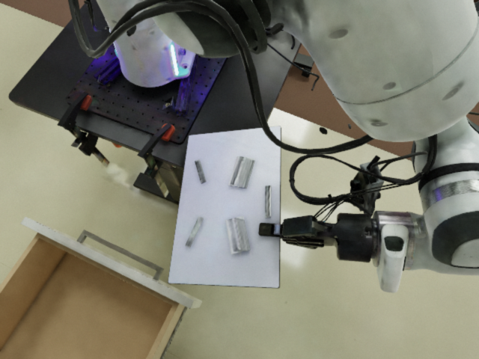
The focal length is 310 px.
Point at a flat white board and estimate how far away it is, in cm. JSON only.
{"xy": [203, 245], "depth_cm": 54.9}
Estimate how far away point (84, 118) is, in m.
0.719
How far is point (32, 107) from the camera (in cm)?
72.9
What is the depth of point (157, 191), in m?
1.381
